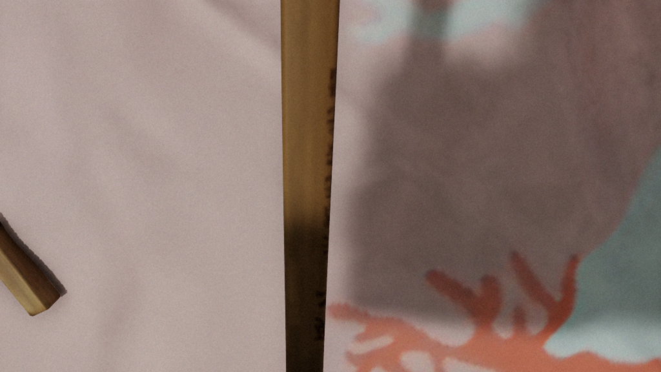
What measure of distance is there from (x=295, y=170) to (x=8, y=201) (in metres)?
0.11

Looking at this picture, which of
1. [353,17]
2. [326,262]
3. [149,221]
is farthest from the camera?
[149,221]

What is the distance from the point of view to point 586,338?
13.8cm

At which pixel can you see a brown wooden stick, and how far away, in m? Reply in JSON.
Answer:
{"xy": [305, 88], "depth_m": 0.058}

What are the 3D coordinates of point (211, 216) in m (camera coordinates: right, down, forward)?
(-0.033, 0.008, 0.130)

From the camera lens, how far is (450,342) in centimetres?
14.1

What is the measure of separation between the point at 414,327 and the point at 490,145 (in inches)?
2.31

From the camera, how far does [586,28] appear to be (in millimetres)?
112

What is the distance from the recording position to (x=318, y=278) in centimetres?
7.2

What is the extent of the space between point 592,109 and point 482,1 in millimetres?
39

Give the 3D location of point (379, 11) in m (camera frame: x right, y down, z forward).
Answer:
(0.011, -0.041, 0.110)

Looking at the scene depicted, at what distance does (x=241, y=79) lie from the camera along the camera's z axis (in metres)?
0.12

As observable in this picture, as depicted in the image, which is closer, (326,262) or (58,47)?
(326,262)

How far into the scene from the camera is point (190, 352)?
146 mm

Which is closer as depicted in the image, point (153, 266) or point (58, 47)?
point (58, 47)

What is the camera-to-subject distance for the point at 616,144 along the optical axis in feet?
0.40

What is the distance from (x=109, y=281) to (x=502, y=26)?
12.6 cm

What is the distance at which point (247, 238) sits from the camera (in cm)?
13.1
